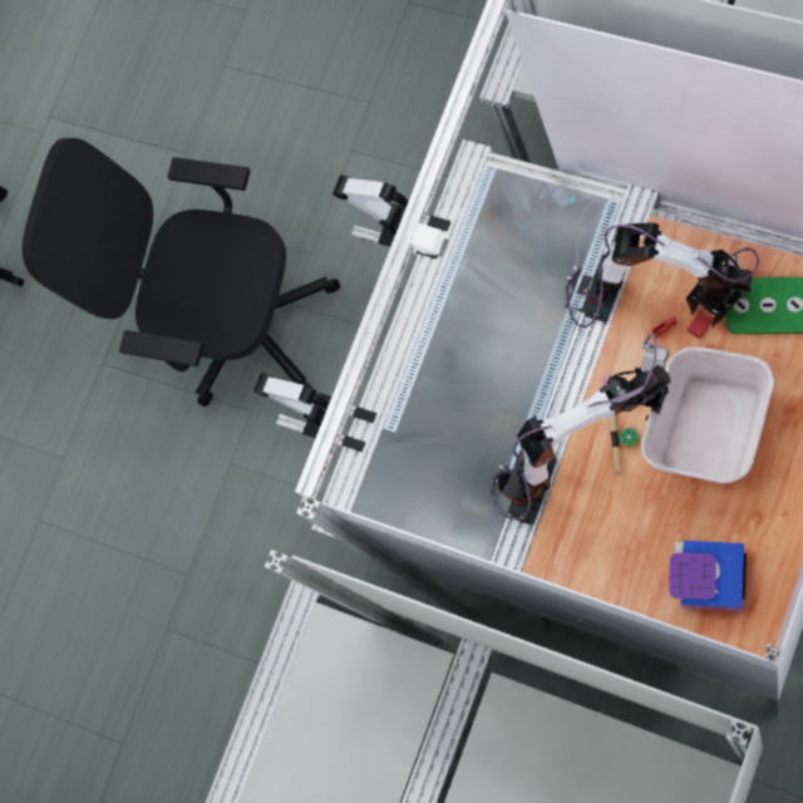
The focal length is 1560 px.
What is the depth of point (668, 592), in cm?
415.8
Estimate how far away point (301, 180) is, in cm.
558.0
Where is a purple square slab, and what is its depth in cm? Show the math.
Position in the image: (694, 582)
Edges: (669, 576), (716, 576)
Apparent span = 716 − 669 = 47 px
Actual span ≈ 12.2 cm
Depth = focal length × actual span ÷ apparent span = 1560 × 12.2 ÷ 47 = 404.9 cm
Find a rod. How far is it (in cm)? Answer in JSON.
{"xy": [627, 434], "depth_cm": 427.1}
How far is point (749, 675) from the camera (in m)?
3.657
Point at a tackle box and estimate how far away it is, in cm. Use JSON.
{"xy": [734, 563], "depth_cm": 405.2}
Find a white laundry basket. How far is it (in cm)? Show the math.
Position in the image: (724, 433)
Edges: (690, 476), (723, 351)
Apparent span = √((723 − 690)² + (476 − 351)²) = 129 px
Actual span ≈ 34.6 cm
Depth = focal length × actual span ÷ apparent span = 1560 × 34.6 ÷ 129 = 418.4 cm
